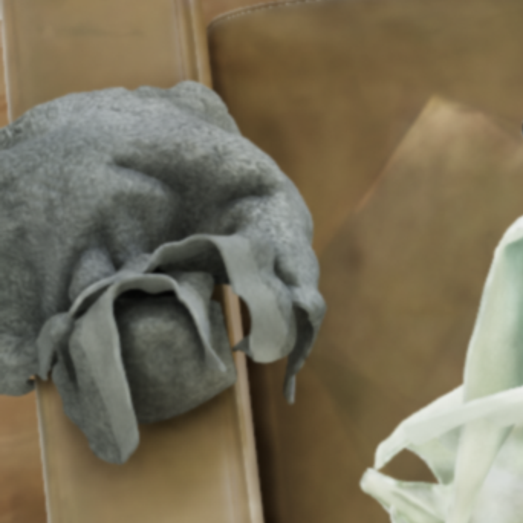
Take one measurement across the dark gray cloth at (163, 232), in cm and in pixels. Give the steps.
Physical size ≈ 18.5 cm
Opposite edges: (163, 88), (163, 420)
Apparent size = 420 − 88 = 332 px
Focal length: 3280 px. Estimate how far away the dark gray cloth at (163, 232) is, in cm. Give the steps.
Distance from the camera = focal length × physical size ÷ apparent size = 3280 × 18.5 ÷ 332 = 182.8 cm
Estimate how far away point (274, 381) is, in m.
1.995
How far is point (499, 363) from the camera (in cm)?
148.0
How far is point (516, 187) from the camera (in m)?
2.012
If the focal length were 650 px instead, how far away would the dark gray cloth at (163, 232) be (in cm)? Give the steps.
Distance from the camera = focal length × physical size ÷ apparent size = 650 × 18.5 ÷ 332 = 36.2 cm
